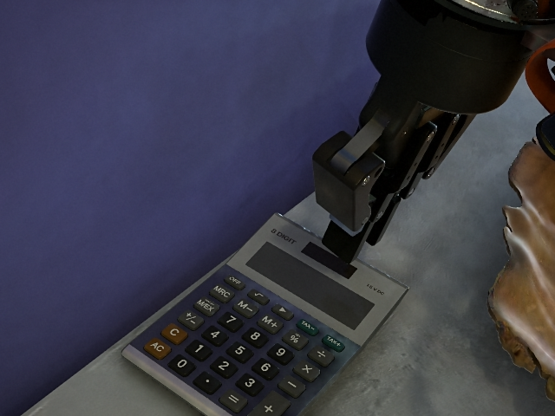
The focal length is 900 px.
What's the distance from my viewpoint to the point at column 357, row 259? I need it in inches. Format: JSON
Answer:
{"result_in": 21.5}
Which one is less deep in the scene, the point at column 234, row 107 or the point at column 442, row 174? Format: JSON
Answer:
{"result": "point at column 234, row 107"}
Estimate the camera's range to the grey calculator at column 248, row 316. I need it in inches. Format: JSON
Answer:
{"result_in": 20.2}
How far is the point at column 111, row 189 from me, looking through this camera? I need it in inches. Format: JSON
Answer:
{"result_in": 18.5}
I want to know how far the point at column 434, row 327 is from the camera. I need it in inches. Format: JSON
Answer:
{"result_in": 21.5}
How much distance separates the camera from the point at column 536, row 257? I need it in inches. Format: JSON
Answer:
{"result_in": 22.2}
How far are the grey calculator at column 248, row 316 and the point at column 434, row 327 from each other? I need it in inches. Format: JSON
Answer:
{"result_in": 4.6}
